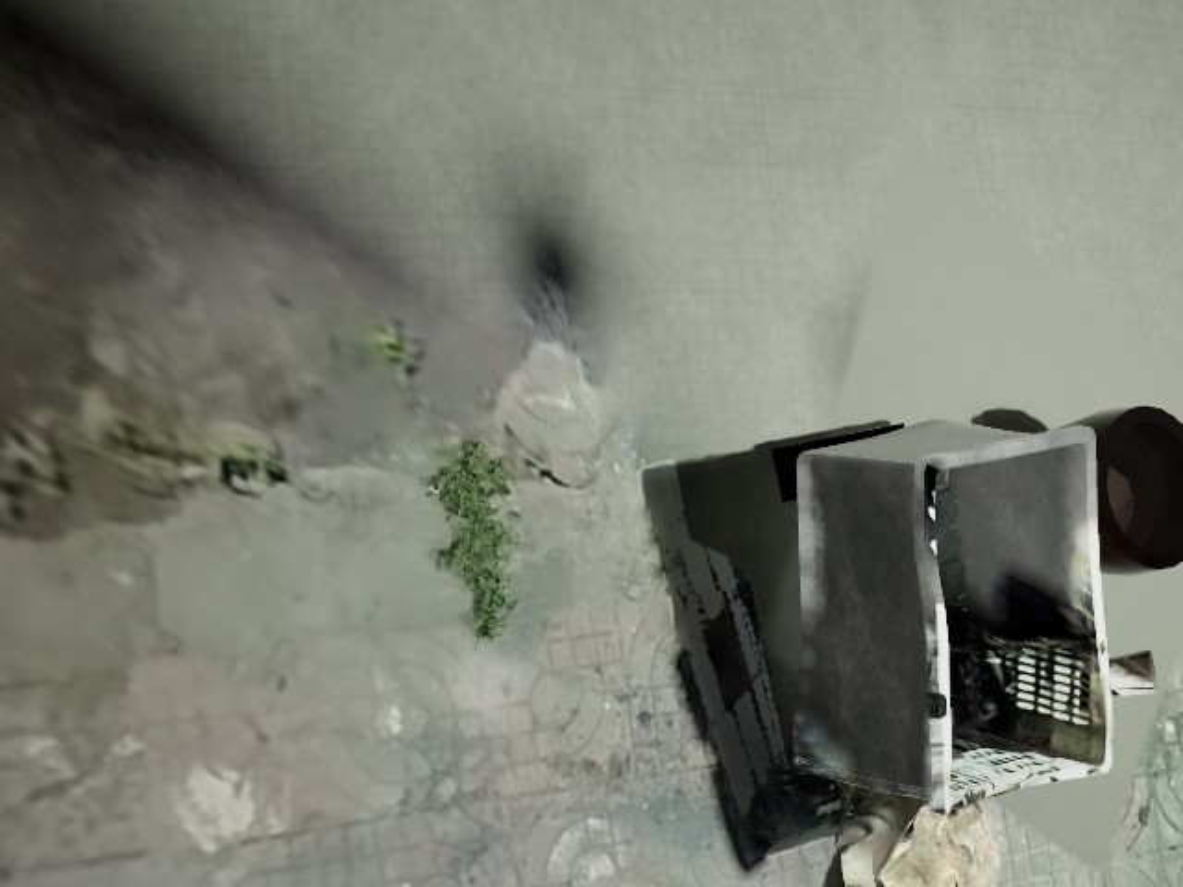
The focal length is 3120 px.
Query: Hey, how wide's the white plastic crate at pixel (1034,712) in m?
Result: about 0.44 metres
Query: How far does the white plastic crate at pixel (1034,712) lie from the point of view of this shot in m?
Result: about 4.63 metres
